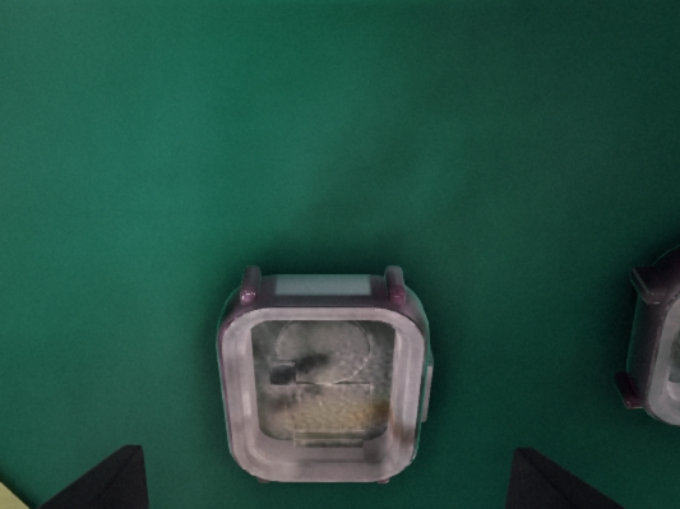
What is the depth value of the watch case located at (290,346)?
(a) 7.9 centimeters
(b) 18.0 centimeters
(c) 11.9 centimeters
(c)

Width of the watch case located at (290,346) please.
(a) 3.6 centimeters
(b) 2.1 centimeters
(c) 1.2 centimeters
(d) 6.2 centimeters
(a)

